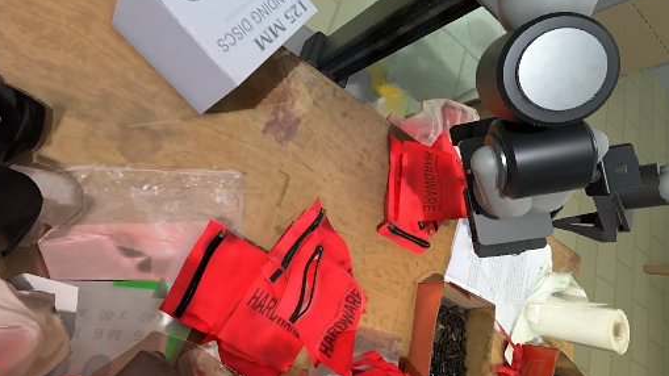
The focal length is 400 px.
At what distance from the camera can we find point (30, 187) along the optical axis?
33.6 centimetres

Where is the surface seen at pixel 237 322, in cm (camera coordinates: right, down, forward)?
(-11.9, 16.1, 48.3)

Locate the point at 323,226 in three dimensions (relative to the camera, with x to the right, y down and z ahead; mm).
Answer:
(-17, 51, 539)

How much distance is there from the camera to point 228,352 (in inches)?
19.24

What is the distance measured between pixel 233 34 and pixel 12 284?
0.29 metres

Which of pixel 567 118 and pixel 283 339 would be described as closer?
pixel 567 118

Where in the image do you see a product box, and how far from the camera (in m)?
(217, 1), 0.397 m

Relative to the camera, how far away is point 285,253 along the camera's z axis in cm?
47.0

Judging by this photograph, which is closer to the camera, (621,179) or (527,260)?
(621,179)

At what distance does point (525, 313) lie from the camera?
2.856 feet

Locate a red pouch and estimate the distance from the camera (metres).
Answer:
(334, 317), 0.520 metres

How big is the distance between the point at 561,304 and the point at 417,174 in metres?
0.47

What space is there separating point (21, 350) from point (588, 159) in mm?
380

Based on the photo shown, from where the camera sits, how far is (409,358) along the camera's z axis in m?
0.68

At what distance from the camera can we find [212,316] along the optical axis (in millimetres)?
488

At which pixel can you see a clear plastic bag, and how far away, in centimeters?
[132, 209], 45.0 centimeters

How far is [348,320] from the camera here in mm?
539

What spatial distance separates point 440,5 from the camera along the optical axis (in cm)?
85.1

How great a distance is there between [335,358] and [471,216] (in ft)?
0.87
